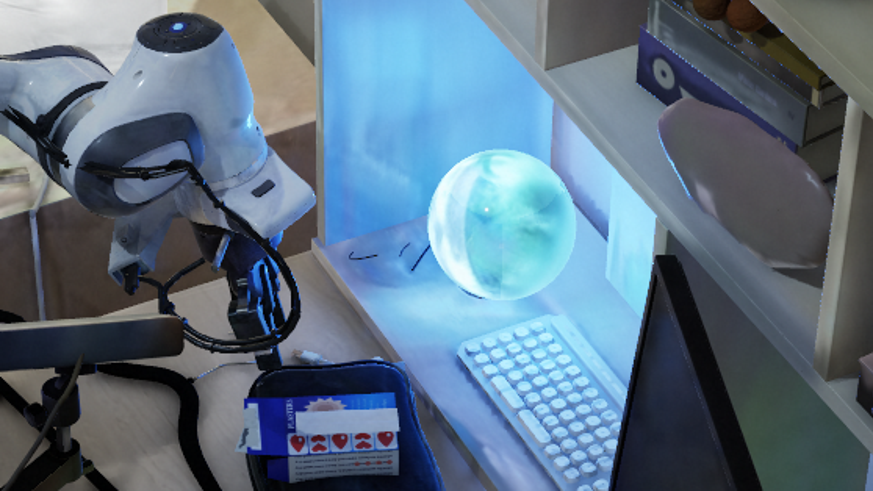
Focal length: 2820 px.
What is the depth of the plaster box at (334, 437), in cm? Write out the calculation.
Real span: about 13.9 cm
Opposite edges: (238, 442), (397, 434)
Span in the image = sqrt((397 - 238)^2 + (442 - 434)^2) = 159 px
Distance from the camera = focal length * real span / span in the image = 2820 * 13.9 / 159 = 246.5 cm
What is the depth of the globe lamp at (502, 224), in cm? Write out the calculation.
Real span: about 14.3 cm
Opposite edges: (502, 150), (502, 299)
Span in the image = 299 - 150 = 149 px
Distance from the camera = focal length * real span / span in the image = 2820 * 14.3 / 149 = 270.6 cm
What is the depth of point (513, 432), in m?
2.58
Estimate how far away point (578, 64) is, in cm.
223.5
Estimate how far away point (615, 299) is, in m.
2.73
